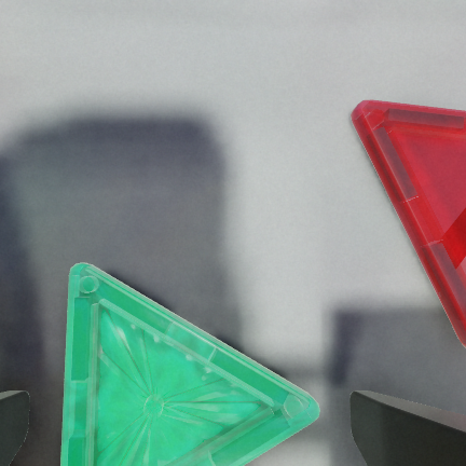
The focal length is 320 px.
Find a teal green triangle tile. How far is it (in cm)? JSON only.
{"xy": [182, 378], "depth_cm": 7.8}
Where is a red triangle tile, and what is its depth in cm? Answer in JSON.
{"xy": [447, 187], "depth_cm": 8.3}
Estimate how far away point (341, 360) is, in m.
0.084
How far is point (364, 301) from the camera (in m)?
0.085
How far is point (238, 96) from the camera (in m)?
0.092
